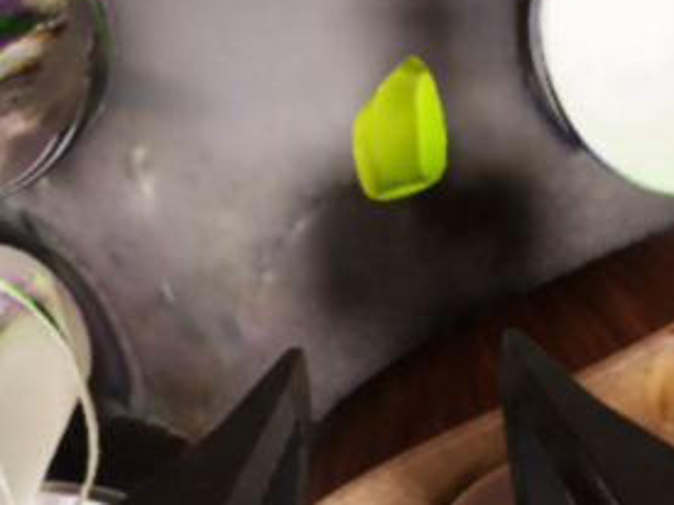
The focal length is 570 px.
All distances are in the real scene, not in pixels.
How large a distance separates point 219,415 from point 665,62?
271mm

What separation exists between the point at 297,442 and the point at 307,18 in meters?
0.17

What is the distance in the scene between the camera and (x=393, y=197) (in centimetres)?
23.7

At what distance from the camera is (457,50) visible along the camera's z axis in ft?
0.71

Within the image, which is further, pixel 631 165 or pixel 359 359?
pixel 359 359

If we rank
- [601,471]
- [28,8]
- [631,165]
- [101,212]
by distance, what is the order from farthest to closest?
1. [101,212]
2. [631,165]
3. [28,8]
4. [601,471]

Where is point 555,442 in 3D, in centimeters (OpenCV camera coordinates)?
(3.1, 2.8, 7.5)

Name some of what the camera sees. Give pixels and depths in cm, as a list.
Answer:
- metal pot (23, 67): 15.8 cm
- lettuce leaf (410, 143): 22.6 cm

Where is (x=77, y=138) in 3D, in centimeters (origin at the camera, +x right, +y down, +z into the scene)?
(-11.1, -4.7, 22.3)

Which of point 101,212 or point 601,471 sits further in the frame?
point 101,212

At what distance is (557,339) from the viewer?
20.3cm

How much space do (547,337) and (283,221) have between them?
0.12 metres

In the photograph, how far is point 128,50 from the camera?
0.738ft

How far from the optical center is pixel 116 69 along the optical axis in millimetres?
228

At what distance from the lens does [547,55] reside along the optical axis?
0.16 meters

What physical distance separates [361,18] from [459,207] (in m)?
0.09

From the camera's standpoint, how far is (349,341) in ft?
0.87

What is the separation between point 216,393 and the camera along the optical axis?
0.922ft
